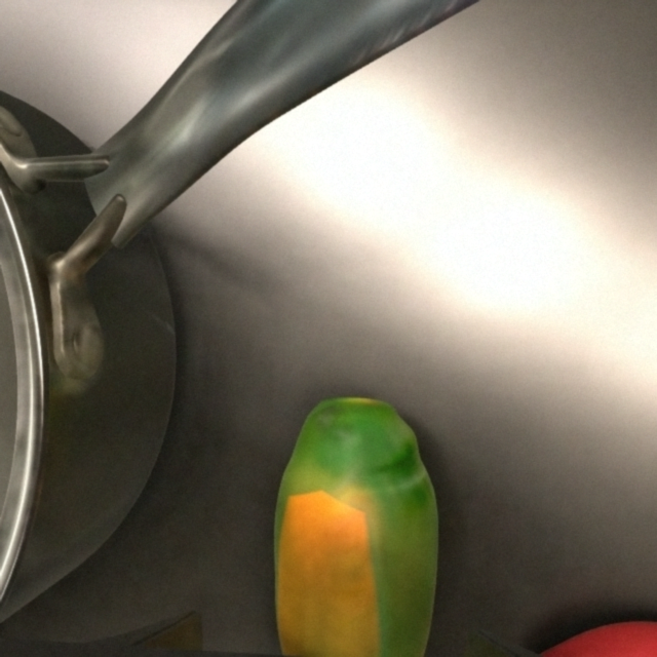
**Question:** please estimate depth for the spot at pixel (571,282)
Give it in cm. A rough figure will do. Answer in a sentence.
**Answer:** The range from the camera to the spot at pixel (571,282) is 17 cm.

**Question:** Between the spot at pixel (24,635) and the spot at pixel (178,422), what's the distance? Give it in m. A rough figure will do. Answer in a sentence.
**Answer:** The real-world distance between the spot at pixel (24,635) and the spot at pixel (178,422) is approximately 0.09 m.

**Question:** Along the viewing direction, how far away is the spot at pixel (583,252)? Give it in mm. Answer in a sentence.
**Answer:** The spot at pixel (583,252) appears at a camera distance of 168 mm.

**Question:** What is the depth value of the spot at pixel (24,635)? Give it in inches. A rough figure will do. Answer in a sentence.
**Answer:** Relative to the camera, the spot at pixel (24,635) sits at a depth of 8 in.

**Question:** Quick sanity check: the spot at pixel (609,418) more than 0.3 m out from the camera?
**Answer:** no

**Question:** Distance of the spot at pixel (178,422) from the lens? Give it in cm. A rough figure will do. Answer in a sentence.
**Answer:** The camera sees the spot at pixel (178,422) at a depth of 19 cm.

